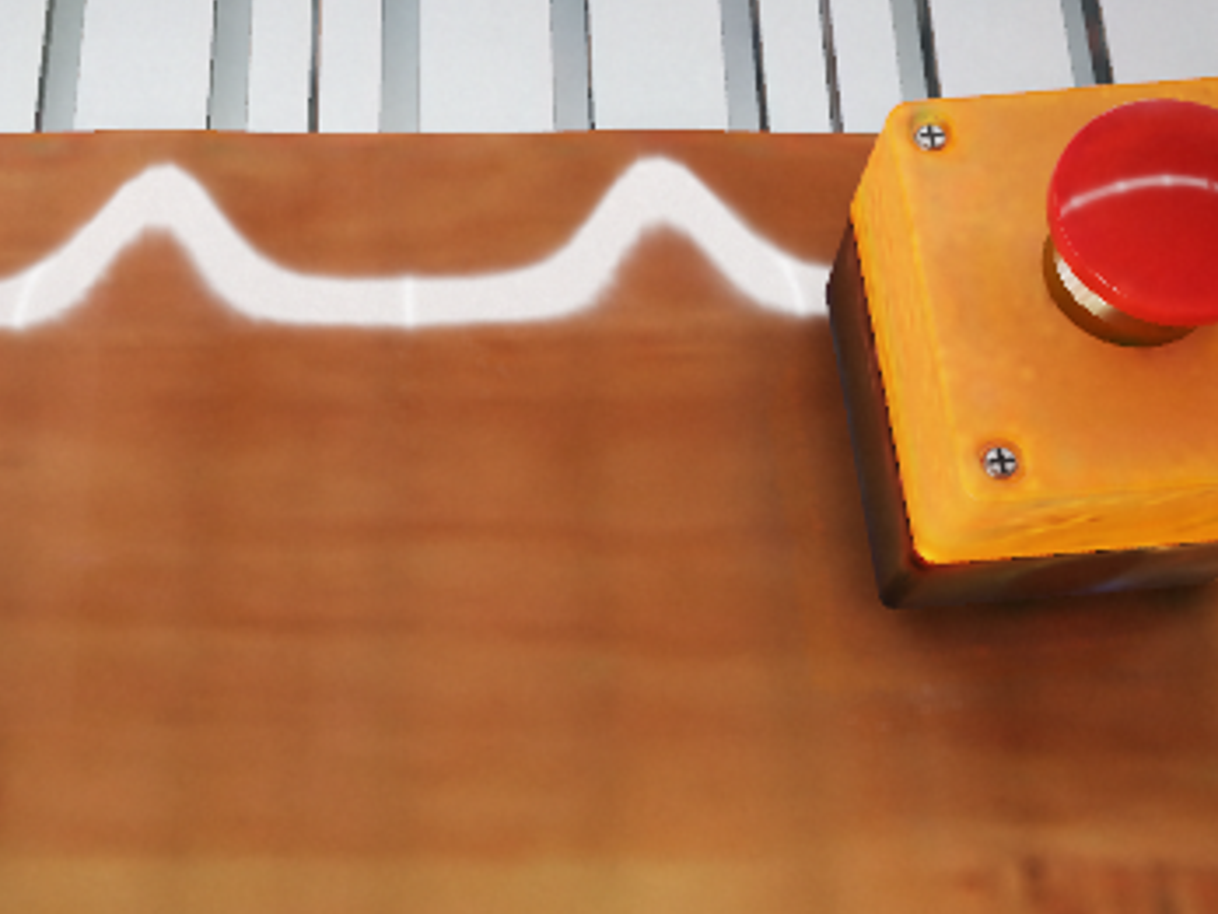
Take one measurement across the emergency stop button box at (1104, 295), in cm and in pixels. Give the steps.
Actual span: about 9.6 cm
Endpoints: (1087, 87), (1129, 591)
Span in pixels = sqrt((1129 - 1087)^2 + (591 - 87)^2) = 506 px
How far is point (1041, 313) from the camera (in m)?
0.261
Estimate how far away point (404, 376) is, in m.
0.331
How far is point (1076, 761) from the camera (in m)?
0.300
